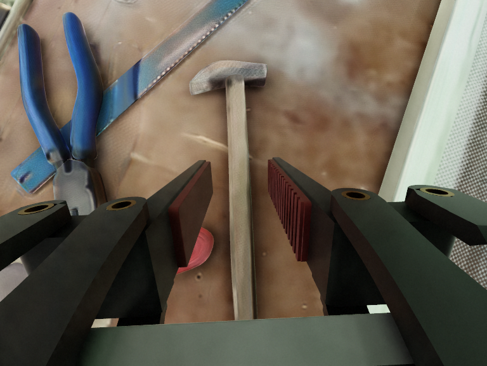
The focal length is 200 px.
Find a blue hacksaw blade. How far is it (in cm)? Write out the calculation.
Location: (217, 11)
Endpoints: (153, 47), (172, 69)
Apparent size = √((172 - 153)² + (69 - 47)²) = 29 px
Actual size ≈ 2.8 cm
Depth = focal length · actual size / apparent size = 200 · 2.8 / 29 = 19.3 cm
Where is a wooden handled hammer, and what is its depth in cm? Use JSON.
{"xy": [239, 203], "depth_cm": 15.1}
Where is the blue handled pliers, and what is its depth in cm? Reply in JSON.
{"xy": [67, 180], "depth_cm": 15.2}
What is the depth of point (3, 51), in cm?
18.2
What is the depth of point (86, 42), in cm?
17.3
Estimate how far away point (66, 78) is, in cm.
18.0
